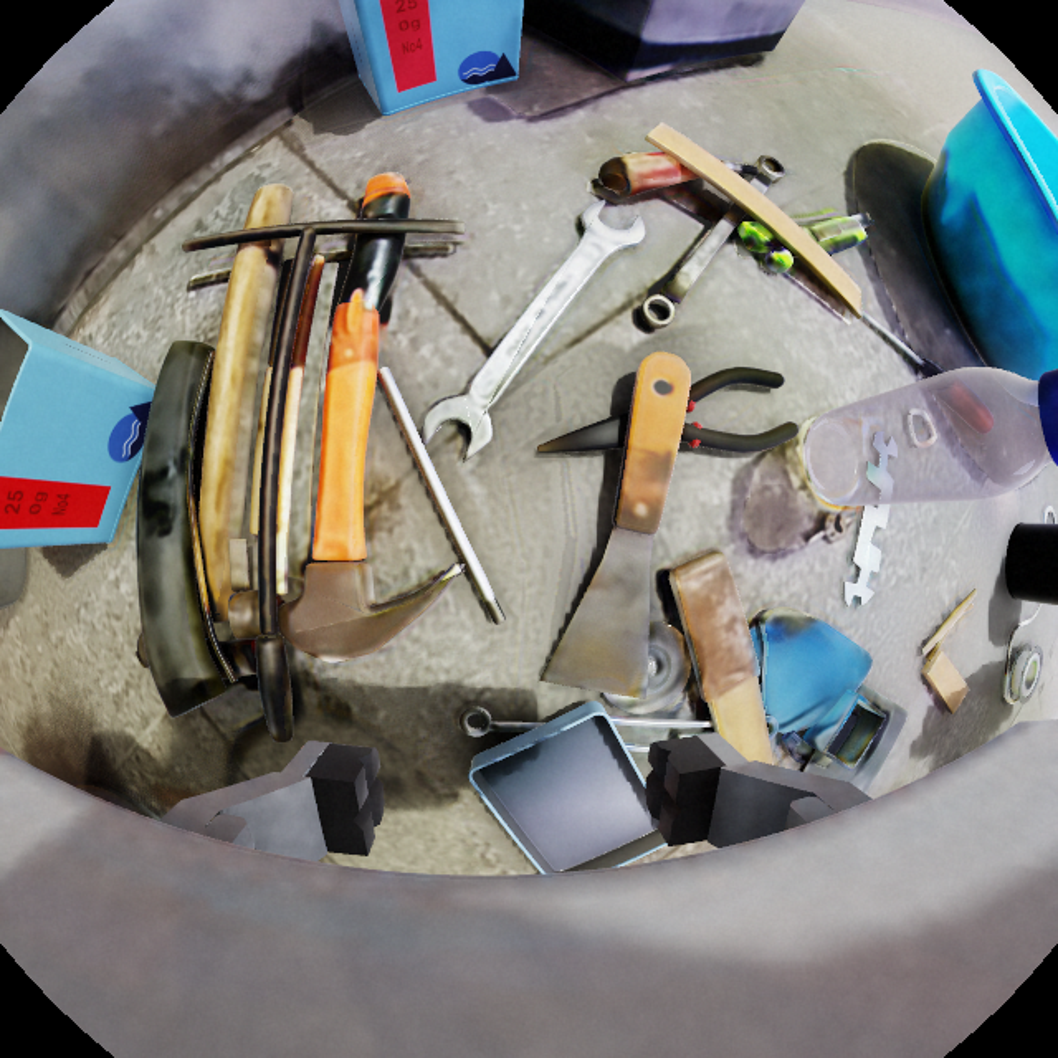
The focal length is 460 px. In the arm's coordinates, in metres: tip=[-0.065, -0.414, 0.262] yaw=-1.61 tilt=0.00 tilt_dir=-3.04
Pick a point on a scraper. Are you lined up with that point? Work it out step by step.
Scraper: at (600, 643)
Where the gripper would land: (503, 619)
Error right in the image ≈ 0.053 m
Error up in the image ≈ -0.013 m
Image right, in the arm's axes = (cos(yaw), sin(yaw)) = (cos(-1.61), sin(-1.61)) = (-0.039, -0.999)
Image up, in the arm's axes = (-sin(yaw), cos(yaw)) = (0.999, -0.039)
Move = error right · image right + error up · image up = 0.053 · (-0.039, -0.999) + (-0.013) · (0.999, -0.039) = (-0.015, -0.052) m
Goal = tip + move = (-0.065, -0.414) + (-0.015, -0.052) = (-0.080, -0.466) m
Length of the move = √((-0.015)² + (-0.052)²) = 0.054 m
Lined up (within 0.02 m)? 0.054 ≥ 0.02, so no
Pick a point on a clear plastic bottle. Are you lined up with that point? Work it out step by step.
Clear plastic bottle: at (951, 433)
Where the gripper would land: (503, 619)
Error right in the image ≈ 0.188 m
Error up in the image ≈ 0.092 m
Image right, in the arm's axes = (cos(yaw), sin(yaw)) = (cos(-1.61), sin(-1.61)) = (-0.039, -0.999)
Image up, in the arm's axes = (-sin(yaw), cos(yaw)) = (0.999, -0.039)
Move = error right · image right + error up · image up = 0.188 · (-0.039, -0.999) + 0.092 · (0.999, -0.039) = (0.085, -0.191) m
Goal = tip + move = (-0.065, -0.414) + (0.085, -0.191) = (0.020, -0.605) m
Length of the move = √(0.085² + (-0.191)²) = 0.209 m
Lined up (within 0.02 m)? 0.209 ≥ 0.02, so no
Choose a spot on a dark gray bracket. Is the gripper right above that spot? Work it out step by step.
Dark gray bracket: at (834, 744)
Where the gripper would land: (503, 619)
Error right in the image ≈ 0.235 m
Error up in the image ≈ -0.107 m
Image right, in the arm's axes = (cos(yaw), sin(yaw)) = (cos(-1.61), sin(-1.61)) = (-0.039, -0.999)
Image up, in the arm's axes = (-sin(yaw), cos(yaw)) = (0.999, -0.039)
Move = error right · image right + error up · image up = 0.235 · (-0.039, -0.999) + (-0.107) · (0.999, -0.039) = (-0.116, -0.231) m
Goal = tip + move = (-0.065, -0.414) + (-0.116, -0.231) = (-0.181, -0.645) m
Length of the move = √((-0.116)² + (-0.231)²) = 0.258 m
Lined up (within 0.02 m)? 0.258 ≥ 0.02, so no
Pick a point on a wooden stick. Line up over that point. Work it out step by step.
Wooden stick: at (711, 171)
Where the gripper would land: (503, 619)
Error right in the image ≈ 0.132 m
Error up in the image ≈ 0.286 m
Image right, in the arm's axes = (cos(yaw), sin(yaw)) = (cos(-1.61), sin(-1.61)) = (-0.039, -0.999)
Image up, in the arm's axes = (-sin(yaw), cos(yaw)) = (0.999, -0.039)
Move = error right · image right + error up · image up = 0.132 · (-0.039, -0.999) + 0.286 · (0.999, -0.039) = (0.281, -0.143) m
Goal = tip + move = (-0.065, -0.414) + (0.281, -0.143) = (0.216, -0.557) m
Length of the move = √(0.281² + (-0.143)²) = 0.315 m
Lined up before the move (within 0.02 m)? 0.315 ≥ 0.02, so no
